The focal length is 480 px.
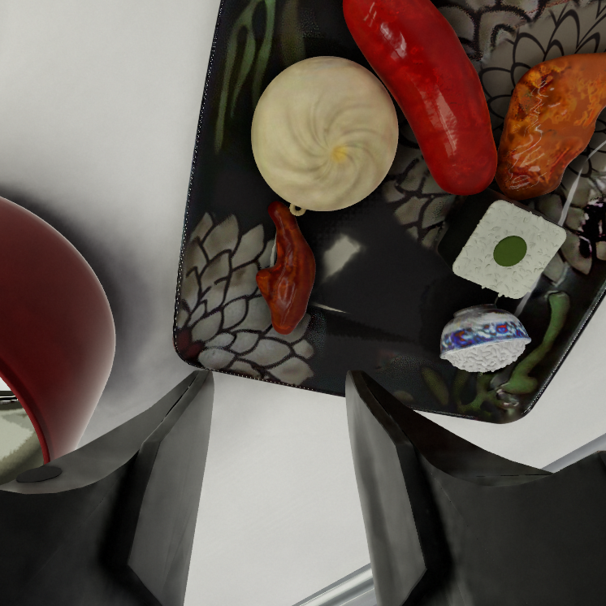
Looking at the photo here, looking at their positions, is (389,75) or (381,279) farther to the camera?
(381,279)

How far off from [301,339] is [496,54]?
0.506 feet

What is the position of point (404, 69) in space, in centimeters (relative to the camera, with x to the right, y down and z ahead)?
(3.7, -8.4, 17.1)

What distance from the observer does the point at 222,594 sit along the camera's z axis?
0.374m

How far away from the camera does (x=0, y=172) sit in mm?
216

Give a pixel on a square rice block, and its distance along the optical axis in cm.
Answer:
(515, 249), 20.9 cm

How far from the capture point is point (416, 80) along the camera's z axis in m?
0.173

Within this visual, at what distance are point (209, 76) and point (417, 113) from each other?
0.080 m

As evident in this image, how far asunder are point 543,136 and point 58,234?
0.213 metres

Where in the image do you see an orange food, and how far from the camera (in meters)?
(562, 132), 0.194 meters

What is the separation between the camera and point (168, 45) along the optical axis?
195mm

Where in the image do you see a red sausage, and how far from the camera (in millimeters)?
(447, 81), 172 millimeters

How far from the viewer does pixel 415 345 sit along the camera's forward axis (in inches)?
10.19

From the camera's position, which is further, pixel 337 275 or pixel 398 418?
pixel 337 275

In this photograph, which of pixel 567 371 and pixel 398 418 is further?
pixel 567 371

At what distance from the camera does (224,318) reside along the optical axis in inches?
9.37

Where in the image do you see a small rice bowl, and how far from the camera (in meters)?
(468,342), 0.223 meters

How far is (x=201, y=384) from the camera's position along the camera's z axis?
0.131m

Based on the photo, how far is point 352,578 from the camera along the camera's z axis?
412 millimetres

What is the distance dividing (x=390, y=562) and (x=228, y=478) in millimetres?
229

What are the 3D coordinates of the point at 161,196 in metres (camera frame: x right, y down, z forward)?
(-0.067, -0.050, 0.224)
